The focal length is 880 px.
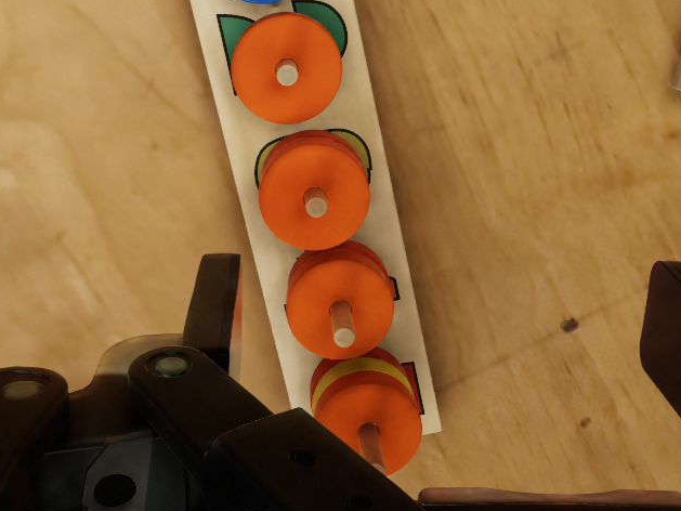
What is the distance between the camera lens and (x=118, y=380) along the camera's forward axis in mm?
122

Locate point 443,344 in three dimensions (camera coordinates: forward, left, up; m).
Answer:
(0.344, -0.039, -0.033)

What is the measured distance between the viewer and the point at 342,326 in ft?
0.921

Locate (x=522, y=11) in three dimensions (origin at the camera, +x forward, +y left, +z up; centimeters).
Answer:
(30.1, -6.3, 8.5)

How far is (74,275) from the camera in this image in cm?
32.3

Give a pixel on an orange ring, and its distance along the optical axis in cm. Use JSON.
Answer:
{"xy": [332, 159], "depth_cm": 28.1}

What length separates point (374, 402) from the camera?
11.85 inches

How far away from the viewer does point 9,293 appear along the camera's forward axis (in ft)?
1.062

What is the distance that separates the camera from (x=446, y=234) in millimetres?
328

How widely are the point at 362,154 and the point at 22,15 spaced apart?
5.00 inches

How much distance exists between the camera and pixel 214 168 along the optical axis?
31.3cm

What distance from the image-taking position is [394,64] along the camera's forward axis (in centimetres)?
30.4

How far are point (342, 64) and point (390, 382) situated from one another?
10.8cm
